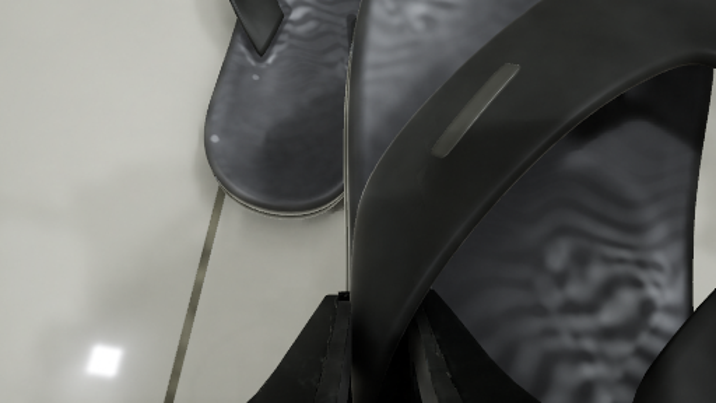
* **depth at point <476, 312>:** 111 mm
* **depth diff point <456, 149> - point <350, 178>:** -32 mm
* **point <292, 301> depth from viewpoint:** 236 mm
